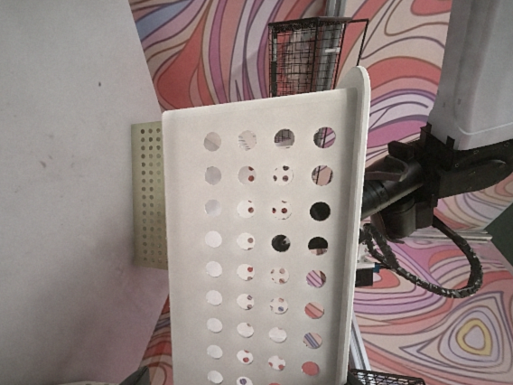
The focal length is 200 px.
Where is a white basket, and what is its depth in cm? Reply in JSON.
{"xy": [210, 264], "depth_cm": 17.4}
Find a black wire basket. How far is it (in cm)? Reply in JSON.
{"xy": [416, 380], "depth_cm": 26.1}
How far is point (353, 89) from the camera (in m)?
0.08
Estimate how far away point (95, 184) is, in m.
0.30
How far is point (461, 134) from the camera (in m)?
0.20
